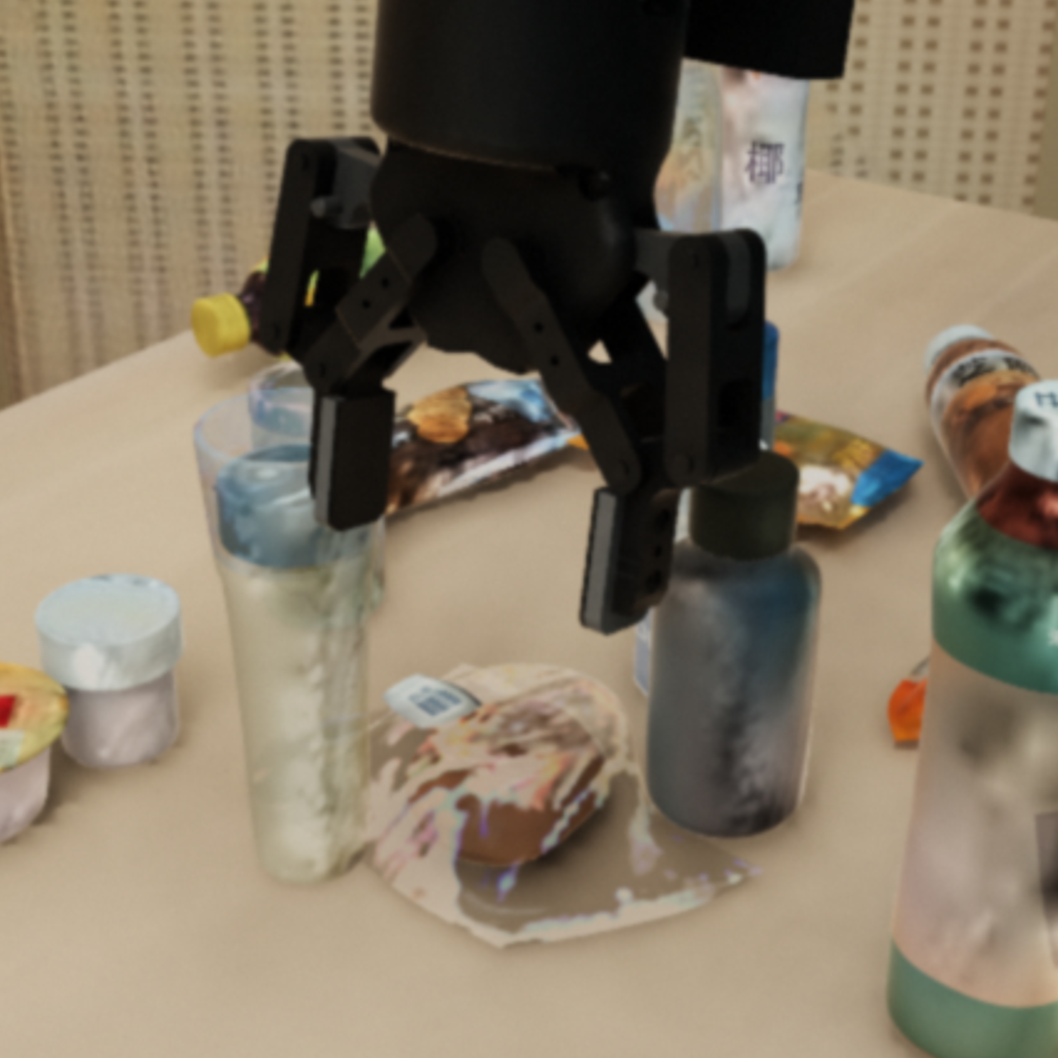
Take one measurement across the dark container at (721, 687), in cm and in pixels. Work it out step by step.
Actual span ≈ 5.9 cm
Opposite edges: (648, 684), (814, 693)
Apparent span = √((814 − 648)² + (693 − 684)²) = 166 px
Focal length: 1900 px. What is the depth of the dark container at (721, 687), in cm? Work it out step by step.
Depth = focal length × actual span ÷ apparent span = 1900 × 5.9 ÷ 166 = 67.5 cm
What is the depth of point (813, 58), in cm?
49.1
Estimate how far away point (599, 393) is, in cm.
45.4
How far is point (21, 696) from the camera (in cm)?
67.6
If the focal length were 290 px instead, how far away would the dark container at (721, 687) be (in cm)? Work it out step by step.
Depth = focal length × actual span ÷ apparent span = 290 × 5.9 ÷ 166 = 10.3 cm
